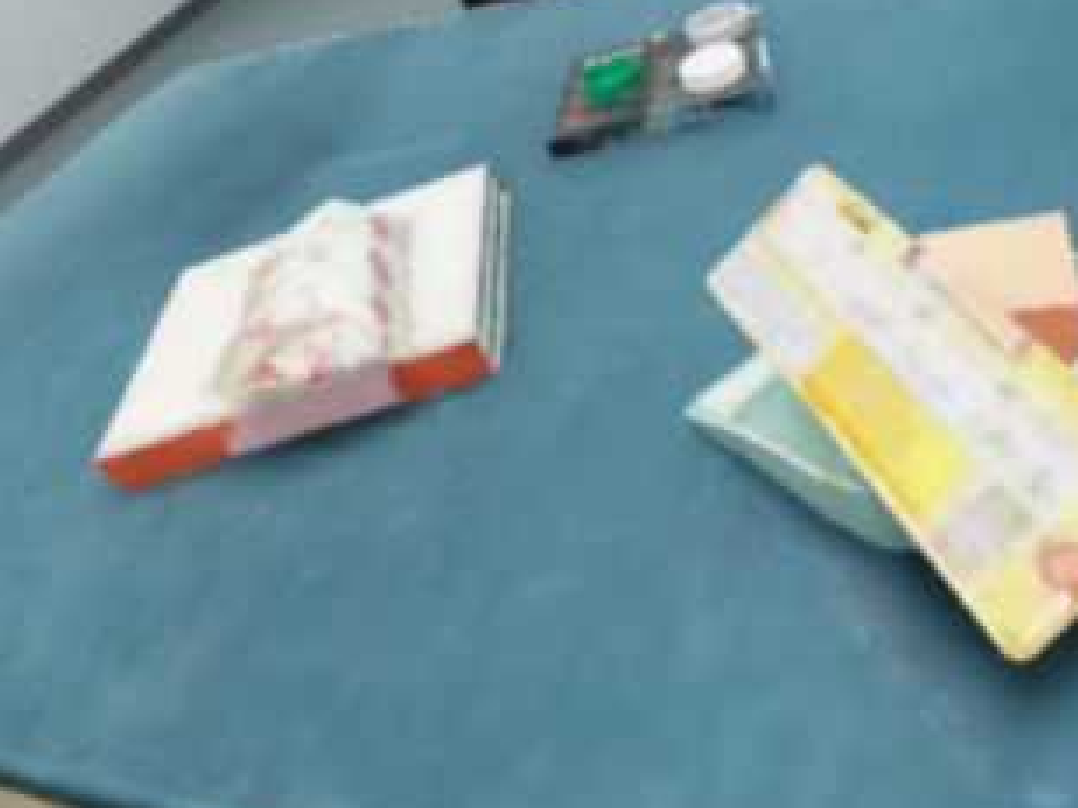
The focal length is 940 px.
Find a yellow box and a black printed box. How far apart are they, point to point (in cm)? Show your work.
Yellow box: pixel (981, 410), depth ≈ 26.8 cm
Black printed box: pixel (568, 124), depth ≈ 57.9 cm
Gap in the image plane ≈ 24.5 cm
Depth gap = 57.9 - 26.8 = 31.1 cm
Straight-line distance = √(gap in the image plane² + depth gap²) = √(24.5² + 31.1²) = 39.6 cm
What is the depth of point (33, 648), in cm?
40.7
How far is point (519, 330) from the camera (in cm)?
46.2
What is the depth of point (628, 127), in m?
0.558
